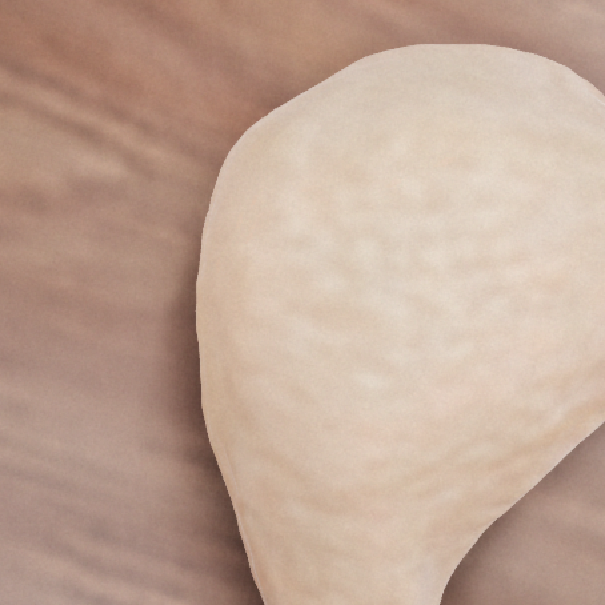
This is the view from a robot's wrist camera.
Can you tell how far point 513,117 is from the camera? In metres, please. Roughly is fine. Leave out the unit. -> 0.07
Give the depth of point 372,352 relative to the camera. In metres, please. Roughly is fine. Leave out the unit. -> 0.07
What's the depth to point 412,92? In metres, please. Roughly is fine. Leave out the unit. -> 0.08
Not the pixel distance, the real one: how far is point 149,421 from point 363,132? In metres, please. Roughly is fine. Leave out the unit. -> 0.05
